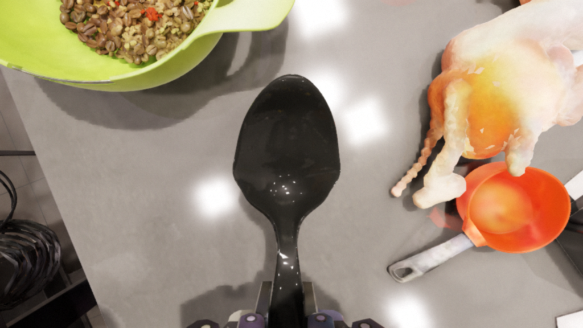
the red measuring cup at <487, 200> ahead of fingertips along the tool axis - 8.5 cm
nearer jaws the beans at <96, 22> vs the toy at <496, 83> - The toy
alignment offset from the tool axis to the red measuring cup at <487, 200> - Right: 17.7 cm and up: 4.4 cm
